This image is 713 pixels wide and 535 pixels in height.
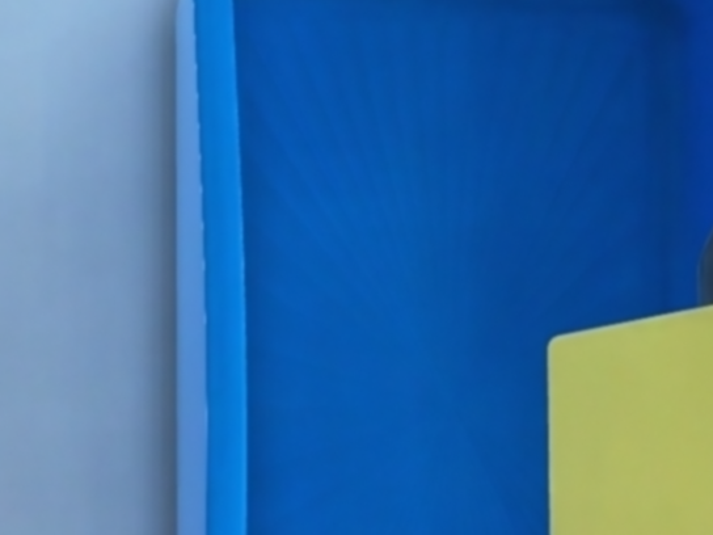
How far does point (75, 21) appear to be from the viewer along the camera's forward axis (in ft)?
0.584

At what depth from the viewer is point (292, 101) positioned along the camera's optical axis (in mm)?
181

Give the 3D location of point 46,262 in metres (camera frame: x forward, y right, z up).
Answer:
(0.176, -0.031, 0.000)

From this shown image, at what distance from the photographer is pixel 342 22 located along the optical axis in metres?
0.182

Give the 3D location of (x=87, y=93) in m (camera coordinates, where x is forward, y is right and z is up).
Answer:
(0.178, -0.028, 0.018)

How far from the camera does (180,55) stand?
0.173m

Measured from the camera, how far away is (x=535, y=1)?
18.7cm

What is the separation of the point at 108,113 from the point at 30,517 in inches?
1.62

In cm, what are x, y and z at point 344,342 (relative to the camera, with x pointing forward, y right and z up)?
(18.0, -0.1, -0.8)

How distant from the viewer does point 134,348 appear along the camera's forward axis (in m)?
0.177

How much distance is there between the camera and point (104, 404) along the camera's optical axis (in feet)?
0.577

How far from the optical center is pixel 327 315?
0.590ft

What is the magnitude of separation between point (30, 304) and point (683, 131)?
0.072 meters

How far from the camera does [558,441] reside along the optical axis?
4.50 inches
